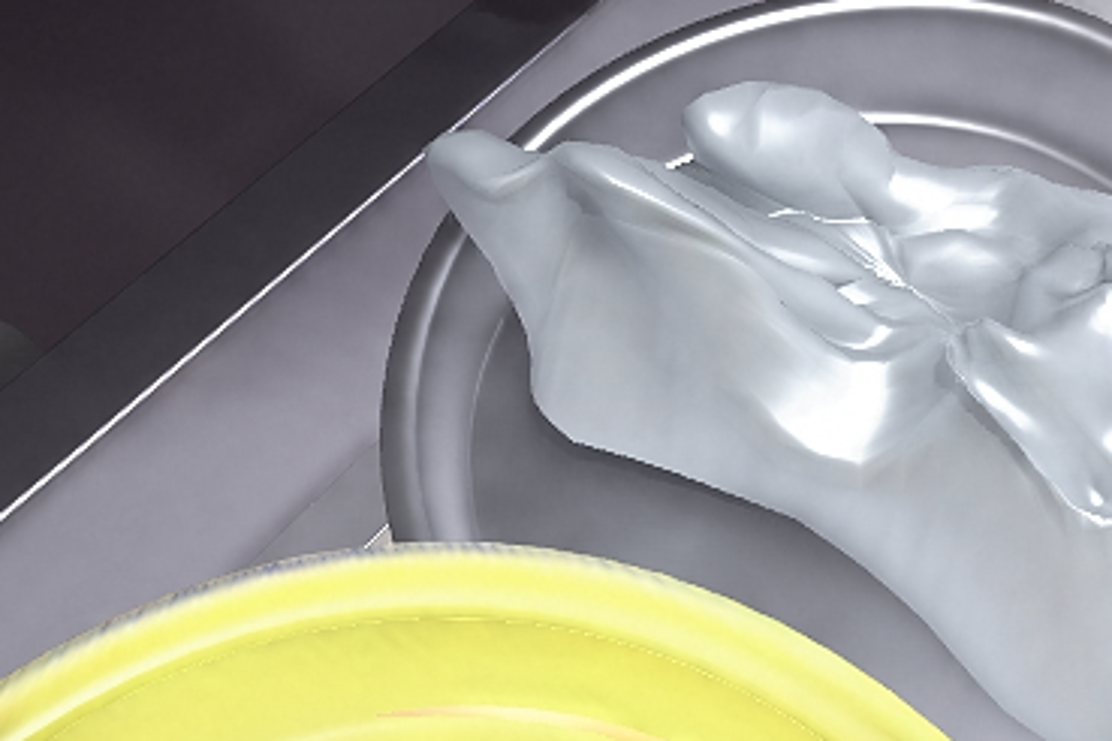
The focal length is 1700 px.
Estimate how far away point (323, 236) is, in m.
0.43
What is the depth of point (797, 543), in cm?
37.1
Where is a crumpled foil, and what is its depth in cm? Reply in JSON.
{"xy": [1008, 387], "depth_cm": 32.1}
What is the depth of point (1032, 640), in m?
0.34
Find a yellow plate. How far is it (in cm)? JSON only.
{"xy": [559, 721], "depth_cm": 30.9}
